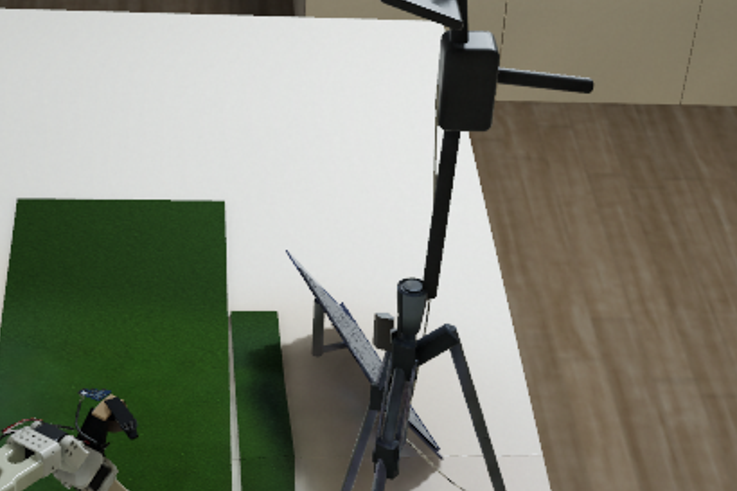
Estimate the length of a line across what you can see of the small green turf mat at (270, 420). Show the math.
True size ≈ 6.8 cm
Edge pixels: (237, 422), (289, 419)
Apparent size = √((289 − 237)² + (422 − 419)²) = 52 px
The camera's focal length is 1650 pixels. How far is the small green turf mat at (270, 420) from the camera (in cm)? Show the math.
Distance = focal length × true size / apparent size = 1650 × 6.8 / 52 = 215.8 cm
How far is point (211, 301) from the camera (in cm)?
235.6
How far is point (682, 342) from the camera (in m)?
3.612
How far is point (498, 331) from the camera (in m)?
2.379
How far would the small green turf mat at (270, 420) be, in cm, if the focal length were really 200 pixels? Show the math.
Distance = focal length × true size / apparent size = 200 × 6.8 / 52 = 26.2 cm
